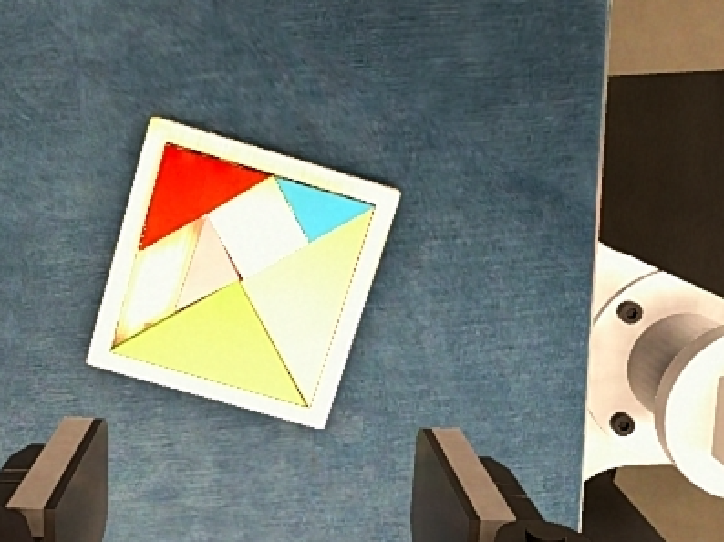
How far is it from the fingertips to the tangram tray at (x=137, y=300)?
26.1 centimetres
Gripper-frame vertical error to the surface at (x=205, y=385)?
down 6.6 centimetres
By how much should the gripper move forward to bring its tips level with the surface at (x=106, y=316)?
24.6 centimetres
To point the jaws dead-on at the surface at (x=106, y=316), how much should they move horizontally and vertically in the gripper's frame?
left 7.1 centimetres, down 3.3 centimetres
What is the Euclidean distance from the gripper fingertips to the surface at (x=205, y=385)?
25.6 centimetres
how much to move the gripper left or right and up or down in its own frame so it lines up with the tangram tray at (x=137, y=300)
left 5.8 centimetres, down 2.6 centimetres
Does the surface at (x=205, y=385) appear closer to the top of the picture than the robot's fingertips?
yes
